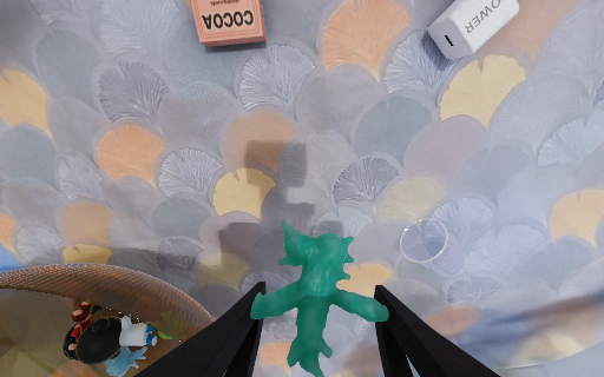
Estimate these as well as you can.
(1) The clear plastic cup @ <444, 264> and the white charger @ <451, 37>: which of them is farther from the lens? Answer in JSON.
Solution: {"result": "clear plastic cup"}
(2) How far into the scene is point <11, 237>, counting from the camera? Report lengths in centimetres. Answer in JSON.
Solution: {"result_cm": 21.4}
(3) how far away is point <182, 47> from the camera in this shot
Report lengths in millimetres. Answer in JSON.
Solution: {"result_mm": 151}
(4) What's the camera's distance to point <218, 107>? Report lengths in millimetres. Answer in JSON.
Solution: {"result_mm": 166}
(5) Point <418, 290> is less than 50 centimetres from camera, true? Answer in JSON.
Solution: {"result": true}
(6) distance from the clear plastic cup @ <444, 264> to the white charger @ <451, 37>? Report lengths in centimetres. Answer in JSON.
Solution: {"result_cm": 15.7}
